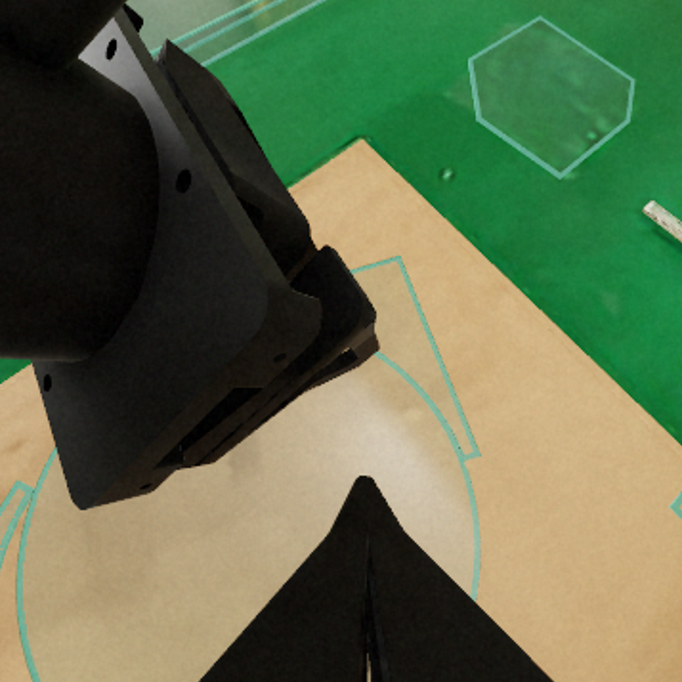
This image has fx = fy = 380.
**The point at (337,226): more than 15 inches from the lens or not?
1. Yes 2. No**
2

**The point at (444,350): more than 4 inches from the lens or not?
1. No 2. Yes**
2

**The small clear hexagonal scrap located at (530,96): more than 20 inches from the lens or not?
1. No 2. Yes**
1

